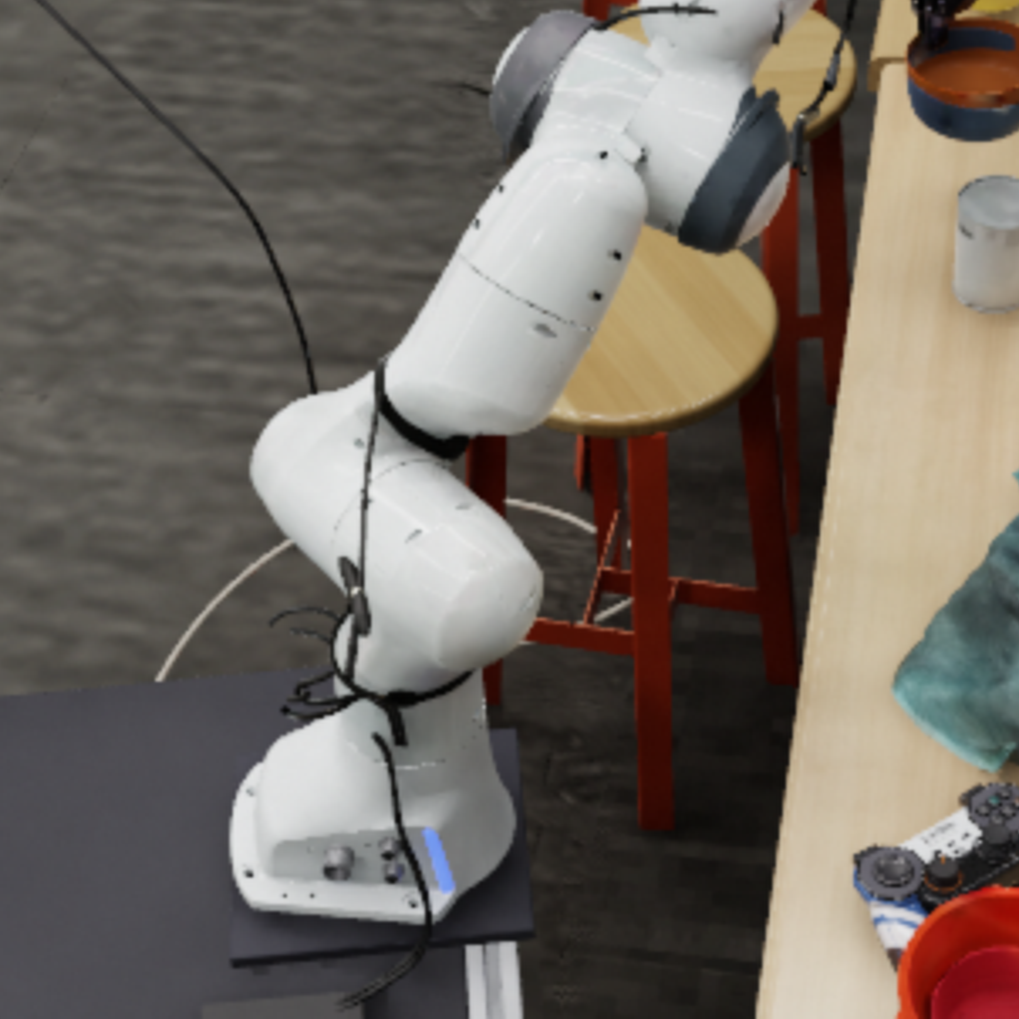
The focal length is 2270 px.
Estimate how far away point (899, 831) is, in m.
1.56
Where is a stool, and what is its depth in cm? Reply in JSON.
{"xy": [666, 332], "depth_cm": 242.0}
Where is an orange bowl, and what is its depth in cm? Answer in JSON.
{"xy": [980, 65], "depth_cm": 200.4}
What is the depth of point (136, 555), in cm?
310.5
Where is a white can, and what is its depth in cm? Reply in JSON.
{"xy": [983, 210], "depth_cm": 190.4}
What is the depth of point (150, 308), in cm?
348.0
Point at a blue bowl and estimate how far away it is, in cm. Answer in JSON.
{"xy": [929, 116], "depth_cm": 194.0}
